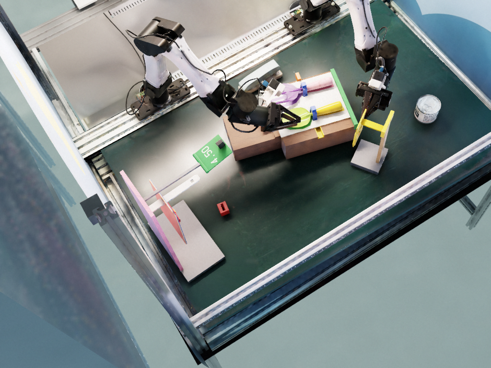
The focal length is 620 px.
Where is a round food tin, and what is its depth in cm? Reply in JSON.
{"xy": [428, 106], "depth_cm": 193.1}
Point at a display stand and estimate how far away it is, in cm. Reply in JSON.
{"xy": [188, 261], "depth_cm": 180.9}
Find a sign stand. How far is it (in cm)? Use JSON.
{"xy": [368, 159], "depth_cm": 190.6}
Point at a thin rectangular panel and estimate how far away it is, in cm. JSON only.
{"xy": [167, 211], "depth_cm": 162.2}
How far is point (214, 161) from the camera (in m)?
1.536
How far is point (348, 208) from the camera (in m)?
1.859
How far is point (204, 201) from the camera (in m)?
1.906
